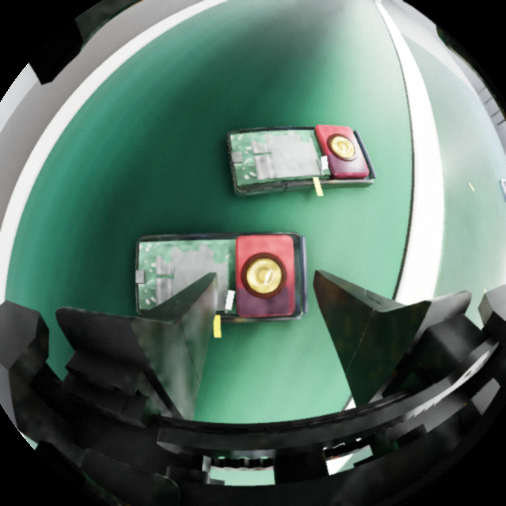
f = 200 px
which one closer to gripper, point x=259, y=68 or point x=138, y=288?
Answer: Point x=138, y=288.
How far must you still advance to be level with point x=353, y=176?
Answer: 4.3 cm.
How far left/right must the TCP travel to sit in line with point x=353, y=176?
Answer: 6.8 cm right.
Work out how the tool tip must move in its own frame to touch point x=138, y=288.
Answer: 8.3 cm left; 1.1 cm down; 0.7 cm forward.
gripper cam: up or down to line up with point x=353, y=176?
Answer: Up.
